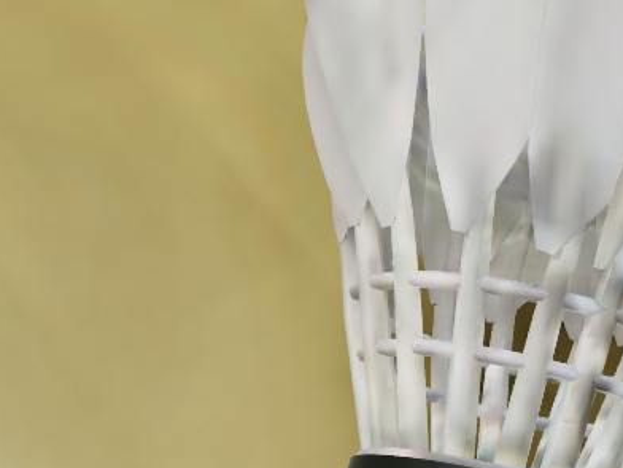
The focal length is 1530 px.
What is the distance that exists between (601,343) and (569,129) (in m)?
0.018

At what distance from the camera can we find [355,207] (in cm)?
13.8

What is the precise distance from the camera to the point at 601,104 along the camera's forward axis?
12.4cm

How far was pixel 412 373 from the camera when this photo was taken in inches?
5.17

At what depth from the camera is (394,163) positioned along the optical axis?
13.3cm

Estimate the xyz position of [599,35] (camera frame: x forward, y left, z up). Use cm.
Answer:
(12.3, -2.3, 1.6)

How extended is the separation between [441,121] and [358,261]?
0.055ft

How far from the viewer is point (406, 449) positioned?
0.429 feet

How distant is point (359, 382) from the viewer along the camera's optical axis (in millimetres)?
141

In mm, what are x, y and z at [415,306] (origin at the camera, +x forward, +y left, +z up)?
(132, -9, -6)

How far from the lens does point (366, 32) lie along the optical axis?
13.6 cm

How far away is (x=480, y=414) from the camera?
0.155 meters

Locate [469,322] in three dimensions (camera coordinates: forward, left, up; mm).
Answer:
(128, -13, -7)

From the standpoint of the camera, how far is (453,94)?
128mm
